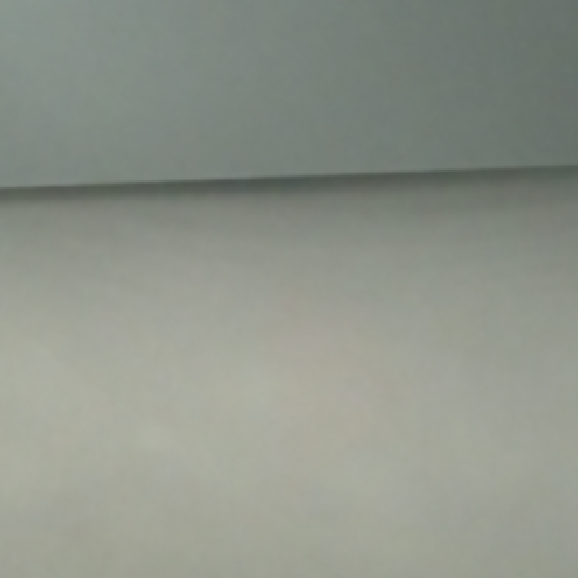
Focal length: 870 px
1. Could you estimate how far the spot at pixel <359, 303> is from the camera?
About 962 mm.
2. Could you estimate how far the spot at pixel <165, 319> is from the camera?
About 1014 mm.
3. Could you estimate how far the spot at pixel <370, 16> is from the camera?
About 838 mm.
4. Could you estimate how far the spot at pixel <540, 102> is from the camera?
About 842 mm.
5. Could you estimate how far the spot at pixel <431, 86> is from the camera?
About 853 mm.
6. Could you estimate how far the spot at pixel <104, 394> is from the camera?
About 1071 mm.
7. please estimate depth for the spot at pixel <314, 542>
Its depth is about 1093 mm.
